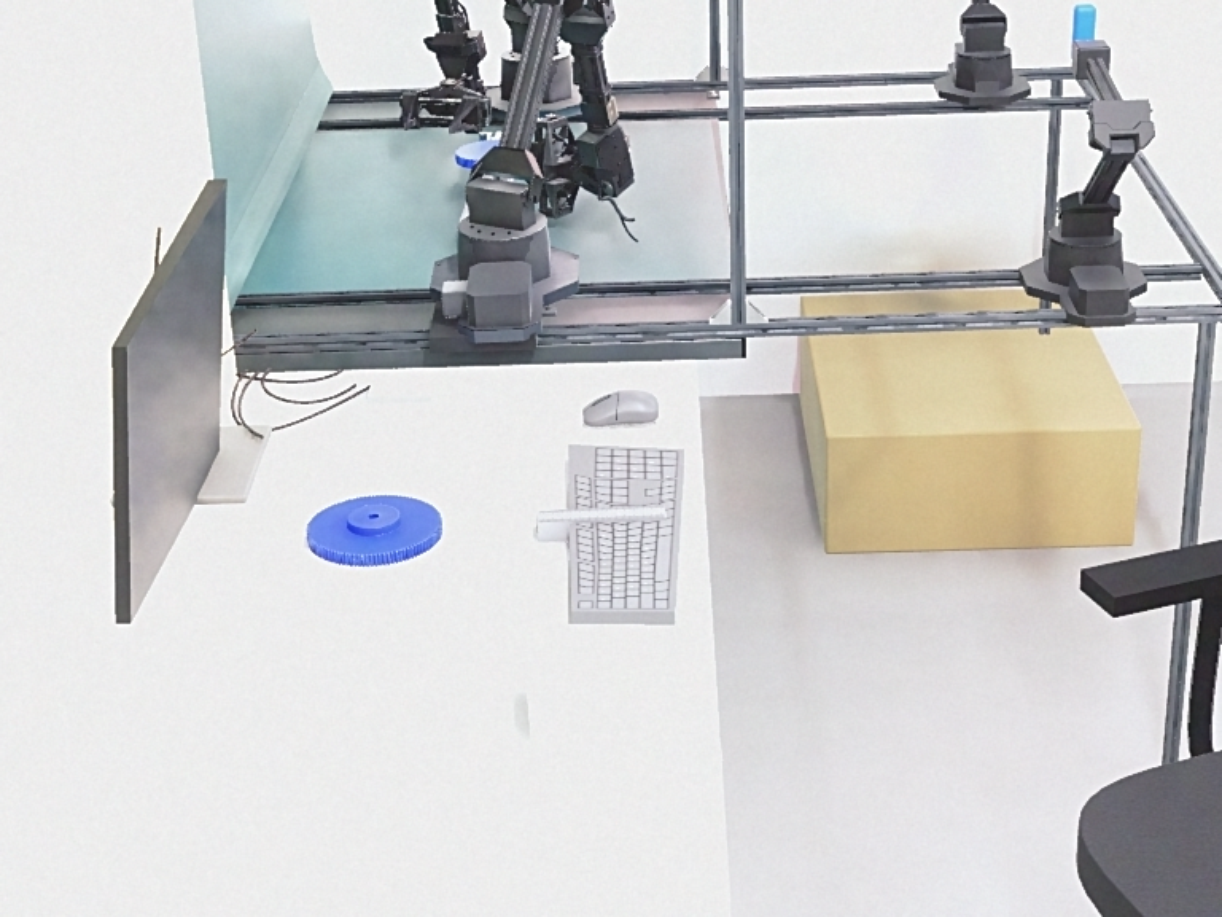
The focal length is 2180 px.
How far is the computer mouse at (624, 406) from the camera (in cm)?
275.4
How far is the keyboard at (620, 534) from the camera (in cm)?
239.6
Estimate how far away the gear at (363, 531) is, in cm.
242.0
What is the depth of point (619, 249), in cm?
323.8
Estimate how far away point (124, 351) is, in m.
2.11
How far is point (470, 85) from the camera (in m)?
3.70
